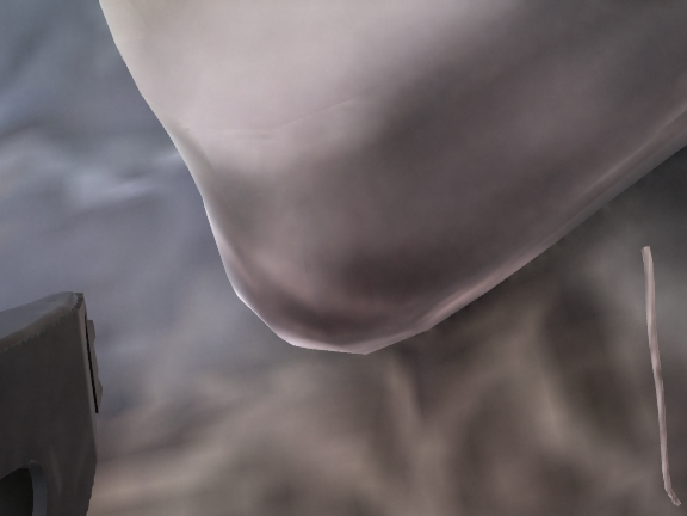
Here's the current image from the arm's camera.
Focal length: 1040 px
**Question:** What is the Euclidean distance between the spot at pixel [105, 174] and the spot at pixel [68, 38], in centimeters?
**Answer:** 2.5 centimeters.

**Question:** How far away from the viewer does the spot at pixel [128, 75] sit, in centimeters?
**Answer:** 15.6 centimeters.

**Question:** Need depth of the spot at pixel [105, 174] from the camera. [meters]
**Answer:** 0.152 meters.

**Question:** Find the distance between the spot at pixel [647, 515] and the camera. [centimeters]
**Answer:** 10.5 centimeters.

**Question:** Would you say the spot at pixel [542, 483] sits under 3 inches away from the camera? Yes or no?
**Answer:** No.

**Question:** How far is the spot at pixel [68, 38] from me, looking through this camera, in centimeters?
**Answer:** 16.1 centimeters.

